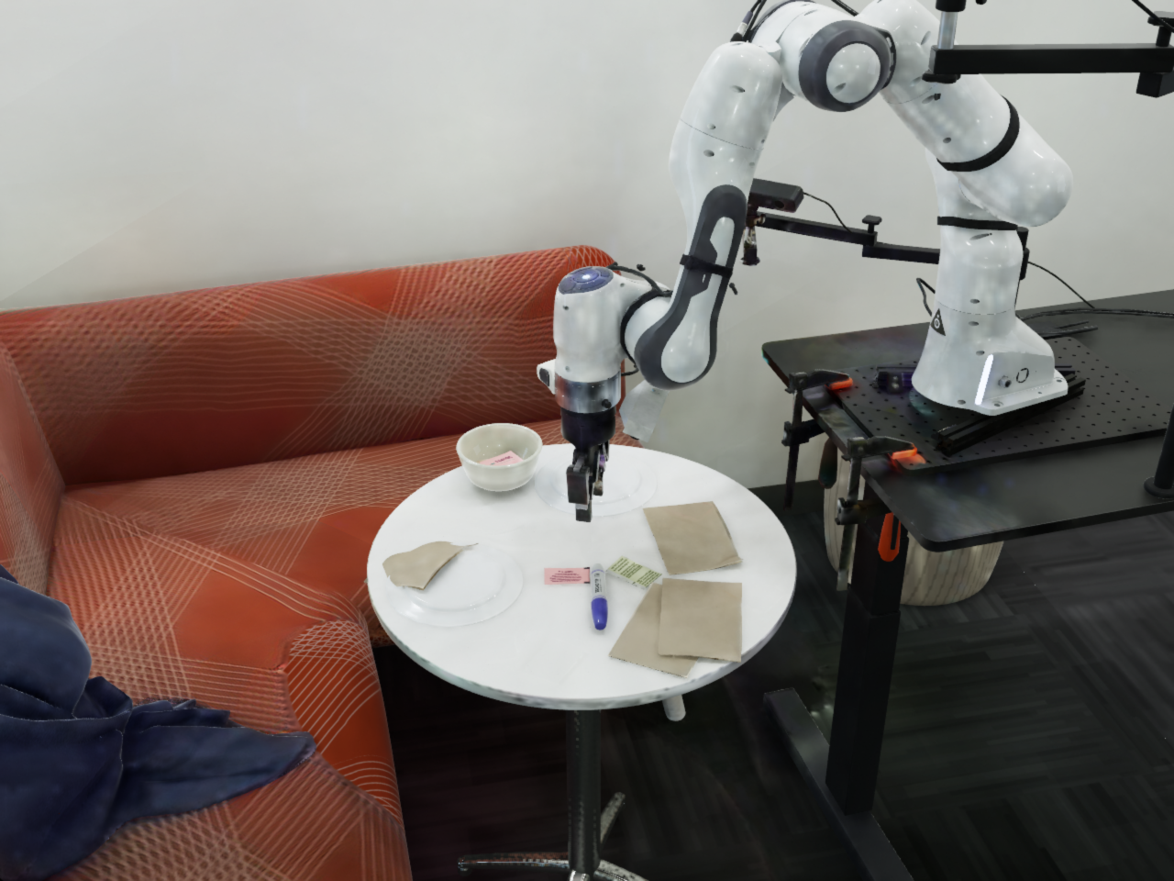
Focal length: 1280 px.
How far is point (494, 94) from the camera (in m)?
2.526
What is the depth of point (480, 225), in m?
2.654
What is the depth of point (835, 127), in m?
2.722
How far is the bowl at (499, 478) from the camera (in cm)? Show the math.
Real size ~ 12.0 cm
Edges: (459, 457), (539, 457)
Apparent size = 539 - 459 = 80 px
Depth = focal length * real size / apparent size = 1280 * 12.0 / 80 = 192.0 cm
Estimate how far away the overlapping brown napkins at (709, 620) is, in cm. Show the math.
Real size ~ 10.7 cm
Edges: (660, 617), (741, 622)
Apparent size = sqrt((741 - 660)**2 + (622 - 617)**2) = 81 px
Depth = focal length * real size / apparent size = 1280 * 10.7 / 81 = 169.1 cm
